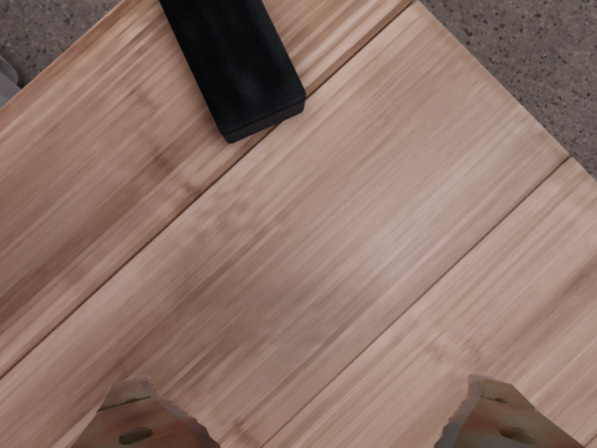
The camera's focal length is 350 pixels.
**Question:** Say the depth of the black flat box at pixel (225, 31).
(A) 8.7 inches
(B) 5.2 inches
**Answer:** A

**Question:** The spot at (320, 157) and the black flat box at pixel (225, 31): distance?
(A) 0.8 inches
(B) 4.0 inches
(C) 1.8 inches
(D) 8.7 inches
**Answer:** B

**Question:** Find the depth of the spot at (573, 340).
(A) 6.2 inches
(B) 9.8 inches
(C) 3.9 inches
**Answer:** B

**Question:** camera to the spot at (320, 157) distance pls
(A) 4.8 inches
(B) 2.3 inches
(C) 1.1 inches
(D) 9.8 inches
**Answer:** D

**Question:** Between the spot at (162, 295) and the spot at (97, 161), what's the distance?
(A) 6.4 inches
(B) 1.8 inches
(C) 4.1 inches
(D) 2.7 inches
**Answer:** C

